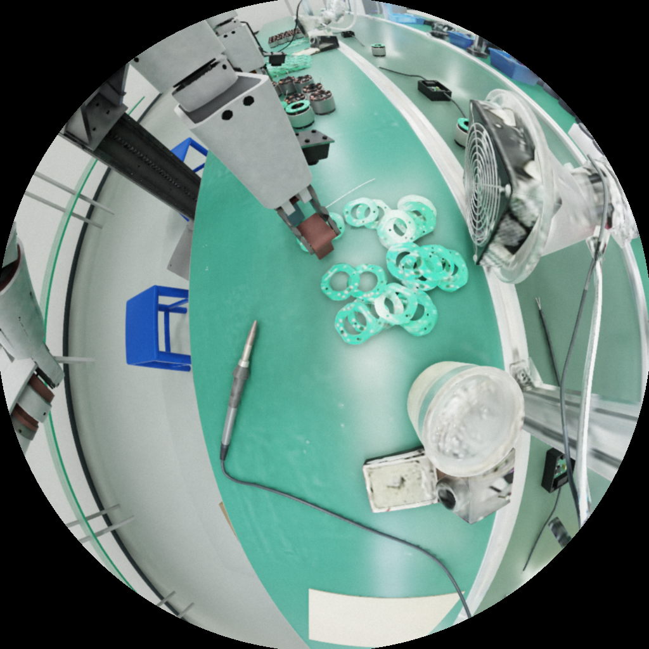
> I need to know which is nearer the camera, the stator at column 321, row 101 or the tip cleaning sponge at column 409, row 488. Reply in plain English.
The nearer one is the tip cleaning sponge.
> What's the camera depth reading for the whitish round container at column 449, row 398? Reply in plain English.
The depth is 153 mm.
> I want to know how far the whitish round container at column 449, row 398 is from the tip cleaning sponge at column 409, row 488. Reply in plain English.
Approximately 125 mm.
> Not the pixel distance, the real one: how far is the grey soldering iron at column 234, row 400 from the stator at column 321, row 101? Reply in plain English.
Around 492 mm.
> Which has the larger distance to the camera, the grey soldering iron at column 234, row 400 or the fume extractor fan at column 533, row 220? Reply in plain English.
The farther one is the grey soldering iron.
